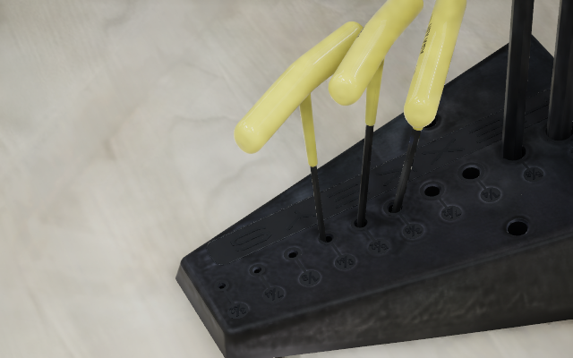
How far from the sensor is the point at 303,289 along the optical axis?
857 mm

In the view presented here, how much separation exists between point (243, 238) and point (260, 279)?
0.084ft

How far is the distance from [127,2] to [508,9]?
0.190m

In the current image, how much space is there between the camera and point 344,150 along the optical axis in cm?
95.7

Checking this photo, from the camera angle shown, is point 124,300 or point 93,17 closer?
point 124,300

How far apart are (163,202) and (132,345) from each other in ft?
0.295

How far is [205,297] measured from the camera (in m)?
0.863

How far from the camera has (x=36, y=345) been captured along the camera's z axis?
86.0 cm

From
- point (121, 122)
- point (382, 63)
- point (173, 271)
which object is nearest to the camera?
point (382, 63)

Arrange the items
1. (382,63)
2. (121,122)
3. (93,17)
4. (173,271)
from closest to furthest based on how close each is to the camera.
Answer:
1. (382,63)
2. (173,271)
3. (121,122)
4. (93,17)

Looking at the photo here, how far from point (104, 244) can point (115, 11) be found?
0.564 ft

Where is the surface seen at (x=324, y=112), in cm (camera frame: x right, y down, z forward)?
(1.8, -3.1, 97.8)

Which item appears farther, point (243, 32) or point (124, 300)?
point (243, 32)

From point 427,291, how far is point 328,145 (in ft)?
0.419

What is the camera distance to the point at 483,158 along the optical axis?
0.894 meters

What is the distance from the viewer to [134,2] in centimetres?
104.4

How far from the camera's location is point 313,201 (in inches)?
35.09

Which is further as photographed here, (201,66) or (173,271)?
(201,66)

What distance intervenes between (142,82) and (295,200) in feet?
0.444

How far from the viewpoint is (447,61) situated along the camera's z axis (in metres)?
0.810

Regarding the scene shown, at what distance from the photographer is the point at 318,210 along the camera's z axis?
2.835ft

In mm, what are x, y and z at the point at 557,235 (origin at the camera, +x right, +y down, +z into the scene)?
(111, 23, 856)

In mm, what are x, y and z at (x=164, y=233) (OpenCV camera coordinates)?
(-53, 24, 913)
